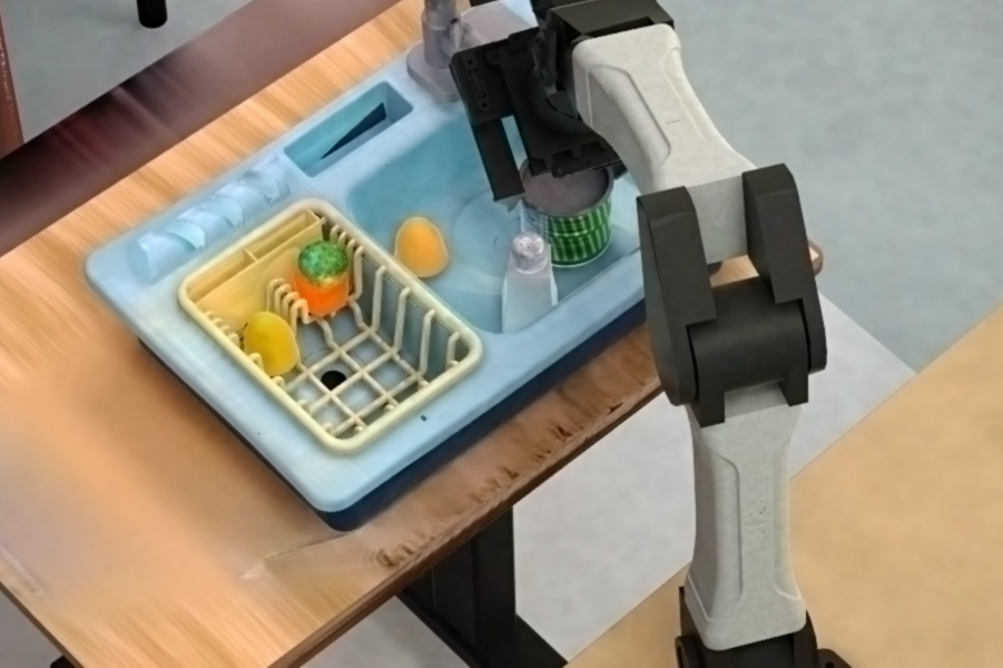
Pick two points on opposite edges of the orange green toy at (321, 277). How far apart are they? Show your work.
Actual span ≈ 5.2 cm
Edge pixels: (321, 240), (321, 315)
Span in the image = 315 - 240 = 75 px
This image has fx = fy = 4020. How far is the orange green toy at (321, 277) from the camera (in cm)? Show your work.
Depth = focal length × actual span / span in the image = 4020 × 5.2 / 75 = 278.7 cm
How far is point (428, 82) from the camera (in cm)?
277.4
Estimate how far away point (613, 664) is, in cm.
262.6
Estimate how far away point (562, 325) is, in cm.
264.4
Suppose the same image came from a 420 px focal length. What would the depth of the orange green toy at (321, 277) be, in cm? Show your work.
Depth = focal length × actual span / span in the image = 420 × 5.2 / 75 = 29.1 cm
